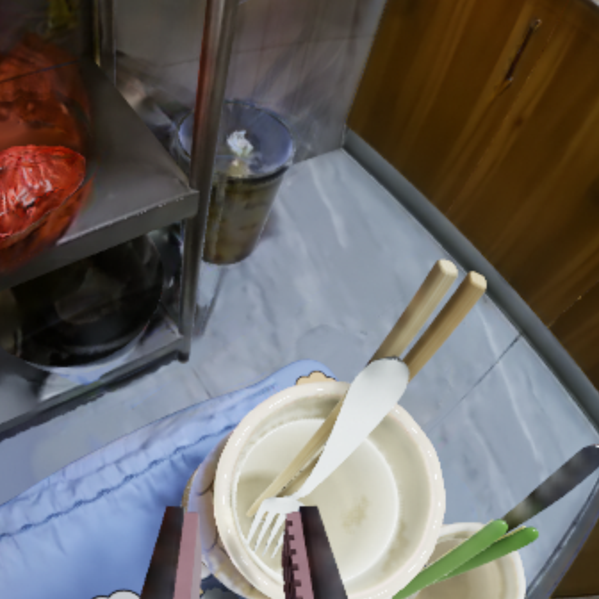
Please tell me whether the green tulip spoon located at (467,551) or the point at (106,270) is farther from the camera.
the point at (106,270)
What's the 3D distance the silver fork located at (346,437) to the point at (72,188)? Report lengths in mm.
380 mm
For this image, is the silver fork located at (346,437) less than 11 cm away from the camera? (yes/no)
no
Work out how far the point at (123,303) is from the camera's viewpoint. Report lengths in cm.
64.1 cm
